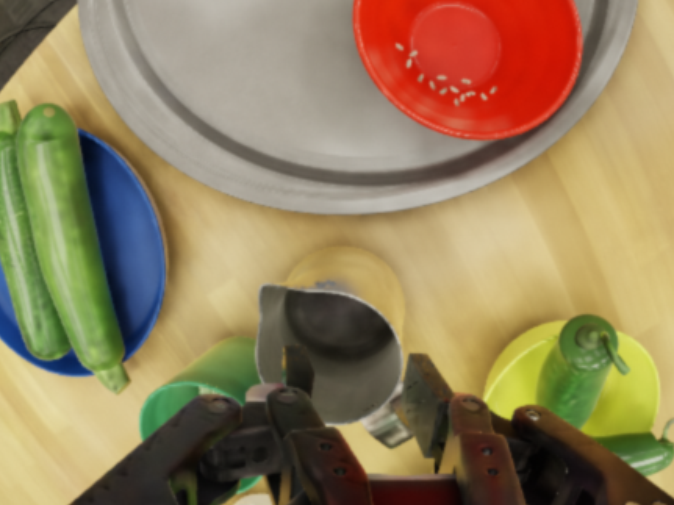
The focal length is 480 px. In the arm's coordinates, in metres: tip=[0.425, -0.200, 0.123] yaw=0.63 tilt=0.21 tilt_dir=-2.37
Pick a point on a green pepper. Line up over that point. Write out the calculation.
Green pepper: at (576, 399)
Going straight down, the gripper lands at: (366, 279)
Gap right in the picture: about 0.121 m
Gap up in the picture: about -0.029 m
Picture right, in the arm's axes = (cos(yaw), sin(yaw)) = (cos(0.63), sin(0.63)) = (0.808, 0.589)
Picture up, in the arm's axes = (-sin(yaw), cos(yaw)) = (-0.589, 0.808)
Move = gap right * picture right + gap up * picture up = 0.121 * (0.808, 0.589) + (-0.029) * (-0.589, 0.808) = (0.115, 0.048) m
Target = tip + move = (0.425, -0.200) + (0.115, 0.048) = (0.540, -0.152) m
Distance to move = sqrt(0.115^2 + 0.048^2) = 0.125 m
Lined up to begin with (within 0.02 m)? 0.125 >= 0.02, so no
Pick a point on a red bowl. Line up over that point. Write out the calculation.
Red bowl: at (493, 44)
Going straight down, the gripper lands at: (366, 279)
Gap right in the picture: about 0.060 m
Gap up in the picture: about 0.147 m
Picture right, in the arm's axes = (cos(yaw), sin(yaw)) = (cos(0.63), sin(0.63)) = (0.808, 0.589)
Picture up, in the arm's axes = (-sin(yaw), cos(yaw)) = (-0.589, 0.808)
Move = gap right * picture right + gap up * picture up = 0.060 * (0.808, 0.589) + 0.147 * (-0.589, 0.808) = (-0.038, 0.154) m
Target = tip + move = (0.425, -0.200) + (-0.038, 0.154) = (0.387, -0.046) m
Distance to move = sqrt((-0.038)^2 + 0.154^2) = 0.159 m
Lined up to begin with (within 0.02 m)? 0.159 >= 0.02, so no
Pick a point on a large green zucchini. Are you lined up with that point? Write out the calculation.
Large green zucchini: at (64, 255)
Going straight down, the gripper lands at: (366, 279)
Gap right in the picture: about -0.174 m
Gap up in the picture: about 0.011 m
Picture right, in the arm's axes = (cos(yaw), sin(yaw)) = (cos(0.63), sin(0.63)) = (0.808, 0.589)
Picture up, in the arm's axes = (-sin(yaw), cos(yaw)) = (-0.589, 0.808)
Move = gap right * picture right + gap up * picture up = -0.174 * (0.808, 0.589) + 0.011 * (-0.589, 0.808) = (-0.147, -0.094) m
Target = tip + move = (0.425, -0.200) + (-0.147, -0.094) = (0.278, -0.294) m
Distance to move = sqrt((-0.147)^2 + (-0.094)^2) = 0.174 m
Lined up (within 0.02 m)? 0.174 >= 0.02, so no
